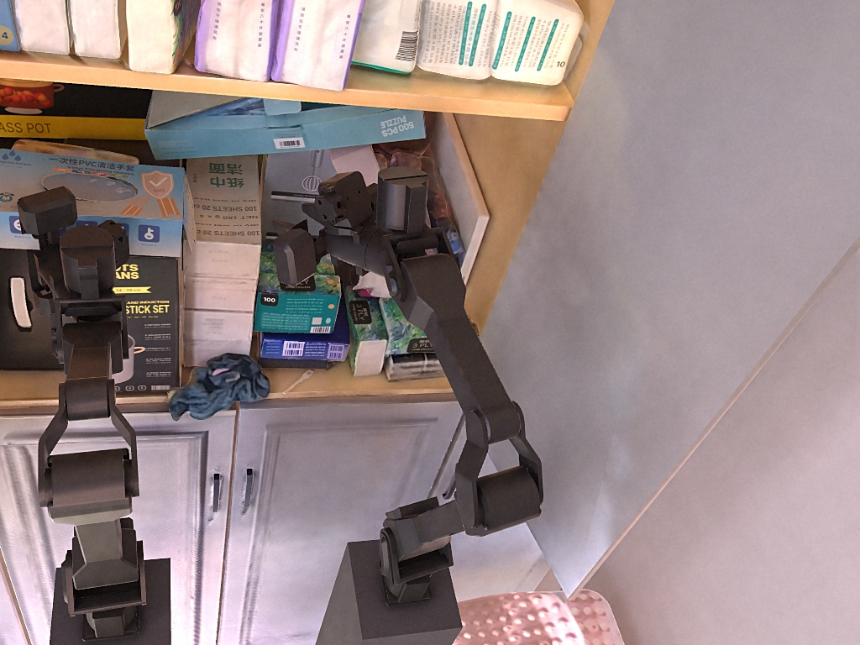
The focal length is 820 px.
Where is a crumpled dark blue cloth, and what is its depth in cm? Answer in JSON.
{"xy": [210, 384], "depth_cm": 138.0}
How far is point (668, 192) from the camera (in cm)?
95.5
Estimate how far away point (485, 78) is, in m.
1.090
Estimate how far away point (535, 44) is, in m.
1.055
